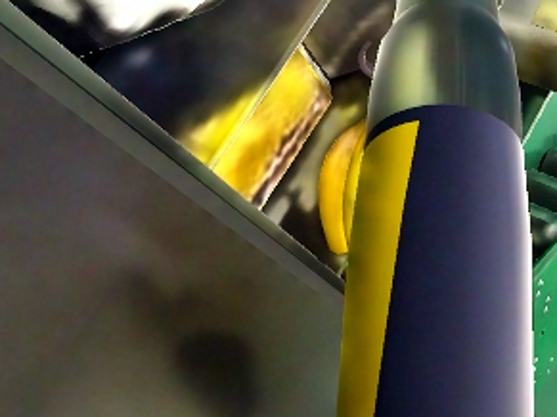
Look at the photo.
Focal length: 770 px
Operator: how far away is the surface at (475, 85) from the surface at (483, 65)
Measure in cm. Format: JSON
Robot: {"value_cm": 0.4}
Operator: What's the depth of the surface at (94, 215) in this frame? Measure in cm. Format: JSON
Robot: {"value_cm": 126.7}
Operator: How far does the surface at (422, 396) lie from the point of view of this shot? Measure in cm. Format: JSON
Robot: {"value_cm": 8.1}
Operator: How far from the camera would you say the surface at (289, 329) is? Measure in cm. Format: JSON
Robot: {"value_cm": 185.3}
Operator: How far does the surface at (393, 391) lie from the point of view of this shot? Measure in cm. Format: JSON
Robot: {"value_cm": 8.2}
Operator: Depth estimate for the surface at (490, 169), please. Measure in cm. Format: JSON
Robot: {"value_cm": 9.5}
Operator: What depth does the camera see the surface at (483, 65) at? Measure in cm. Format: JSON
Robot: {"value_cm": 10.4}
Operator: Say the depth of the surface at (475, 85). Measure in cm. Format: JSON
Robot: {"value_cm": 10.2}
